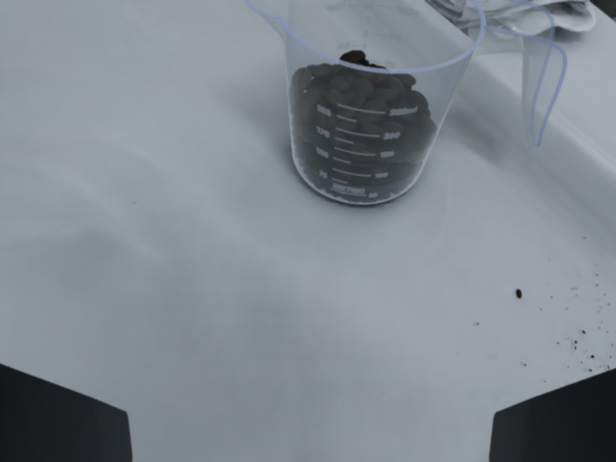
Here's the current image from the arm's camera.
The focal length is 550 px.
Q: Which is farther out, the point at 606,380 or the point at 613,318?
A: the point at 613,318
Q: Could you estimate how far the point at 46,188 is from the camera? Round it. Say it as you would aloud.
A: twenty-seven centimetres
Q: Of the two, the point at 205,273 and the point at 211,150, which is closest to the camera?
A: the point at 205,273
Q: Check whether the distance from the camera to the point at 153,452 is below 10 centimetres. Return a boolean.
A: false
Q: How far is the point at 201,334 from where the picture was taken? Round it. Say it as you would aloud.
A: twenty-two centimetres
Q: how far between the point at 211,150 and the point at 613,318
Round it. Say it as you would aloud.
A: twenty centimetres
